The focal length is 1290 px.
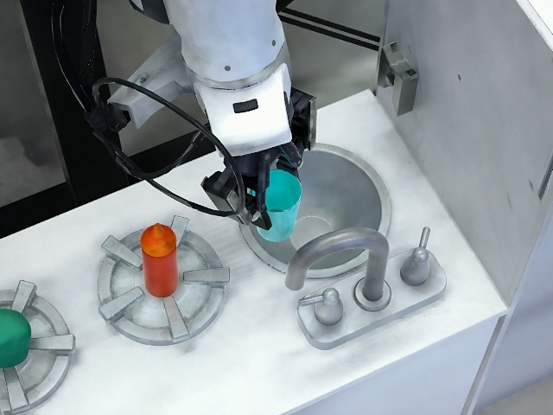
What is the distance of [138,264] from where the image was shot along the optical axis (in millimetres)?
1317

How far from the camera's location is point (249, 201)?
120.3 cm

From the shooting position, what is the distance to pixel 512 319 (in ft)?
4.618

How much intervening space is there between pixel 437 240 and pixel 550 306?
170 millimetres

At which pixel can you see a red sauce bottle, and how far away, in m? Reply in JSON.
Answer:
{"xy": [158, 275], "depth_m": 1.273}

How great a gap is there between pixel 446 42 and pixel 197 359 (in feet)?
1.304

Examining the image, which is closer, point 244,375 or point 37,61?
point 244,375

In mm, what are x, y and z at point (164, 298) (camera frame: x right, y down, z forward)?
(-113, 92, 1299)

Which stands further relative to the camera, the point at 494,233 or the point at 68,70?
the point at 494,233

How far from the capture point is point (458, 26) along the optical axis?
116.2 centimetres

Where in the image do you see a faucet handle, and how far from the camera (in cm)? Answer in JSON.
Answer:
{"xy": [327, 309], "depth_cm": 127.2}

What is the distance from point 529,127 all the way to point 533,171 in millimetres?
47

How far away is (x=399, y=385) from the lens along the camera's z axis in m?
1.398

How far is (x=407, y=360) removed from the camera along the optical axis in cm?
133.9

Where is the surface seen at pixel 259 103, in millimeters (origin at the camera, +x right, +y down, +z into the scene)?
(-14, -85, 1060)

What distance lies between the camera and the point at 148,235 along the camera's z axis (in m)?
1.240

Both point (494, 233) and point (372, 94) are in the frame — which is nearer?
point (494, 233)

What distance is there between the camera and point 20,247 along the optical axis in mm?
1352

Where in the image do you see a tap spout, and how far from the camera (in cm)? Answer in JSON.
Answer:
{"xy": [359, 237], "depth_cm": 118.0}

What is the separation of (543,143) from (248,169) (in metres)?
0.263
